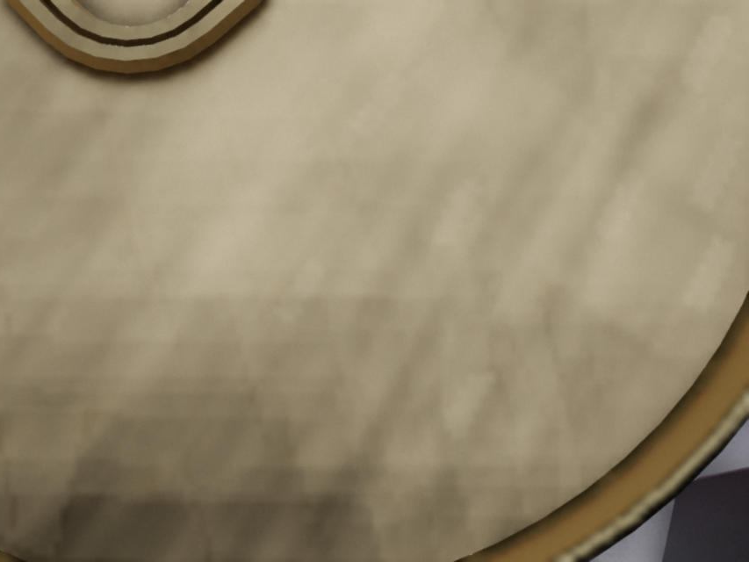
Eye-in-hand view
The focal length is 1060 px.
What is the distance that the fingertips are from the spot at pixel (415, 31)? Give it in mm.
About 44 millimeters.

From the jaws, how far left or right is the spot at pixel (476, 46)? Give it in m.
0.018 meters right.

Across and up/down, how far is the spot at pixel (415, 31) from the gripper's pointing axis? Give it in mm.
14 millimeters right / 41 millimeters up.

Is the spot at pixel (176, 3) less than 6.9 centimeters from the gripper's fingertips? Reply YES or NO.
YES.

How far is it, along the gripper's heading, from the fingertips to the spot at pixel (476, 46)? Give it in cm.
About 0.5 centimeters.

